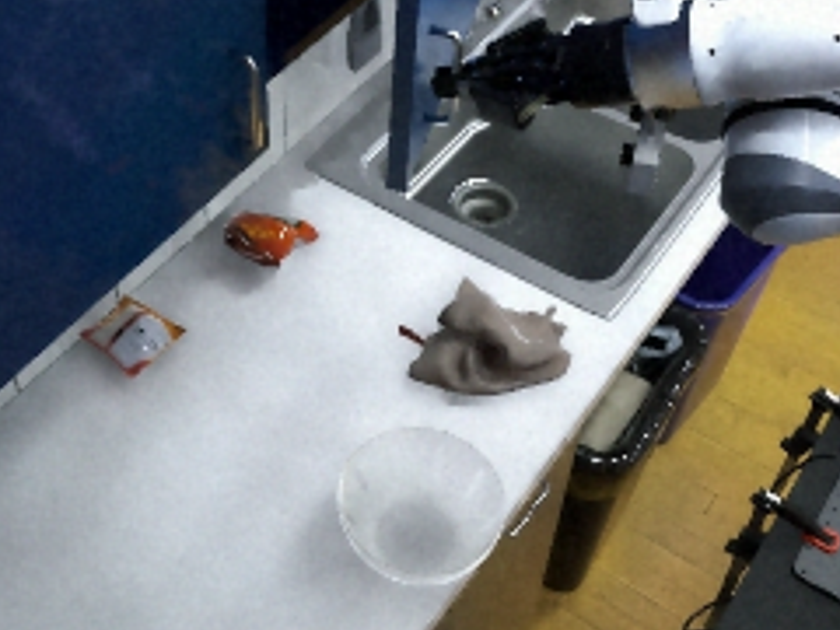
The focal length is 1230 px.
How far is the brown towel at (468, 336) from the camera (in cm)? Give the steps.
True span ≈ 22.9 cm
Opposite edges: (399, 336), (563, 336)
Span in pixels = 563 - 399 = 164 px
Distance from the camera = focal length · true span / span in pixels = 1230 · 22.9 / 164 = 171.8 cm
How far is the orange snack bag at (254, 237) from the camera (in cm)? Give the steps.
True span ≈ 11.5 cm
Opposite edges: (224, 232), (300, 245)
Span in pixels = √((300 - 224)² + (245 - 232)²) = 77 px
Distance from the camera = focal length · true span / span in pixels = 1230 · 11.5 / 77 = 183.7 cm
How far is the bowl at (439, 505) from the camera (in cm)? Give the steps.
True span ≈ 19.5 cm
Opposite edges: (362, 444), (480, 562)
Span in pixels = √((480 - 362)² + (562 - 444)²) = 167 px
Distance from the camera = focal length · true span / span in pixels = 1230 · 19.5 / 167 = 143.6 cm
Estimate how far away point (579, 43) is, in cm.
101.7
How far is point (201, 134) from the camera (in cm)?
109.0
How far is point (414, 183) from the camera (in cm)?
213.7
